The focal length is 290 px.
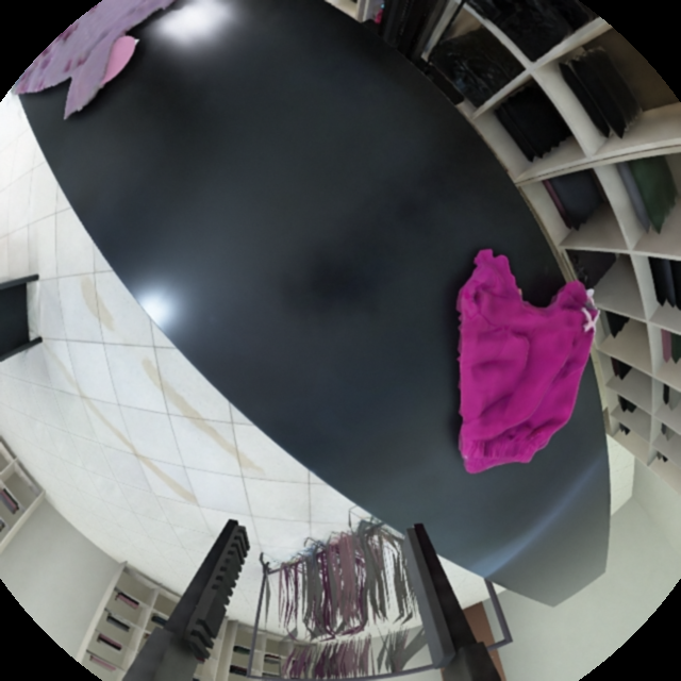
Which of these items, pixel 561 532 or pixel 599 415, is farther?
pixel 561 532

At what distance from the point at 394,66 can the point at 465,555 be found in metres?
0.660

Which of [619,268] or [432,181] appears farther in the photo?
[619,268]

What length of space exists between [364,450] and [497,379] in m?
0.146

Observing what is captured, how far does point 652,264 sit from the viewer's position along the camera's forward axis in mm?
533

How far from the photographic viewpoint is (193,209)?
0.649ft

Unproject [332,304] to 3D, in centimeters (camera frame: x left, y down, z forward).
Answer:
(0.6, -2.8, 22.6)

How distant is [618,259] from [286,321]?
1657mm

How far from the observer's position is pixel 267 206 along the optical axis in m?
0.200

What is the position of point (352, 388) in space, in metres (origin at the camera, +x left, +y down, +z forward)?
(-0.011, 0.043, 0.250)

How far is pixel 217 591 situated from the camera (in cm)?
5.4

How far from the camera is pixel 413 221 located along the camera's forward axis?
0.205 metres

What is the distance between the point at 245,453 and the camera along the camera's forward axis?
1542mm

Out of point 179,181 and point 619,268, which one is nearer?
point 179,181

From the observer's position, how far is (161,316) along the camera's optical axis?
22.6cm

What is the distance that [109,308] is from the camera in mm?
1255

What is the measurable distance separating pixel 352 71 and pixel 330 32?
0.054 meters
